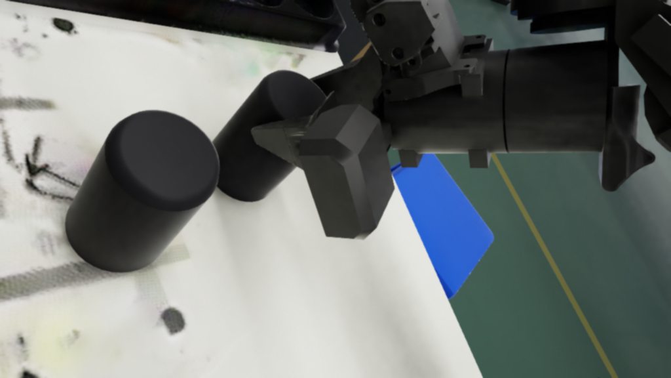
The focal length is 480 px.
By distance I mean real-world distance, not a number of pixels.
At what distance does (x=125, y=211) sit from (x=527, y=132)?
8.11 inches

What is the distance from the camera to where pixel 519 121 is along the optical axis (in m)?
0.242

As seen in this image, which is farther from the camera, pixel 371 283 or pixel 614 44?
pixel 371 283

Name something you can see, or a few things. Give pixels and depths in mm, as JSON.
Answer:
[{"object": "black cylinder", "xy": [144, 159], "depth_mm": 231}]

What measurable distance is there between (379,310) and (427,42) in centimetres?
24.1

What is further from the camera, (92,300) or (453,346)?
(453,346)

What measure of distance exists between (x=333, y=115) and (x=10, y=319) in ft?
0.649

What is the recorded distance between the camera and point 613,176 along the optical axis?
238mm

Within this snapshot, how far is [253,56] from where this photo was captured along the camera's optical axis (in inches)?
18.12

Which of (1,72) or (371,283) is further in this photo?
(371,283)

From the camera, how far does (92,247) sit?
26.9 centimetres

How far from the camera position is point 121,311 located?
0.282 metres

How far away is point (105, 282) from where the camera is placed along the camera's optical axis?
0.933 feet

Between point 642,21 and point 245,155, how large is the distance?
23.7cm

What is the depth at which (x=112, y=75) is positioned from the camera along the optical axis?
1.163ft

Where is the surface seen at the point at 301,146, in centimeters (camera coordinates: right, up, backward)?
(-1.6, 2.0, -22.3)

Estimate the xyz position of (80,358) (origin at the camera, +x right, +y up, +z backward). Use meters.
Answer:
(-0.138, -0.092, -0.259)

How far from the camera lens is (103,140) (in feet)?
1.071
